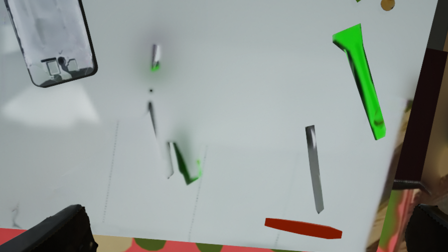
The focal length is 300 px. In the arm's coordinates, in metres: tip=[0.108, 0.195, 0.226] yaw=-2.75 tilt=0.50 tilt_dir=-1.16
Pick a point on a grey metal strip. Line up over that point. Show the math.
Grey metal strip: pixel (316, 182)
Where the gripper would land: (238, 153)
Error right in the image ≈ 0.084 m
Error up in the image ≈ -0.030 m
Image right, in the arm's axes = (cos(yaw), sin(yaw)) = (cos(-2.75), sin(-2.75)) = (-0.924, -0.382)
Image up, in the arm's axes = (-sin(yaw), cos(yaw)) = (0.382, -0.924)
Move = error right × image right + error up × image up = 0.084 × (-0.924, -0.382) + (-0.030) × (0.382, -0.924) = (-0.089, -0.004) m
New position = tip + move = (0.108, 0.195) + (-0.089, -0.004) = (0.019, 0.191) m
Distance to move = √((-0.089)² + (-0.004)²) = 0.089 m
Lined up already (within 0.02 m)? 0.089 ≥ 0.02, so no
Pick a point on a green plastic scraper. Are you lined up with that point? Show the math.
Green plastic scraper: pixel (347, 38)
Where the gripper would land: (238, 153)
Error right in the image ≈ 0.112 m
Error up in the image ≈ 0.120 m
Image right, in the arm's axes = (cos(yaw), sin(yaw)) = (cos(-2.75), sin(-2.75)) = (-0.924, -0.382)
Image up, in the arm's axes = (-sin(yaw), cos(yaw)) = (0.382, -0.924)
Move = error right × image right + error up × image up = 0.112 × (-0.924, -0.382) + 0.120 × (0.382, -0.924) = (-0.058, -0.154) m
New position = tip + move = (0.108, 0.195) + (-0.058, -0.154) = (0.050, 0.041) m
Distance to move = √((-0.058)² + (-0.154)²) = 0.165 m
Lined up (within 0.02 m)? 0.165 ≥ 0.02, so no
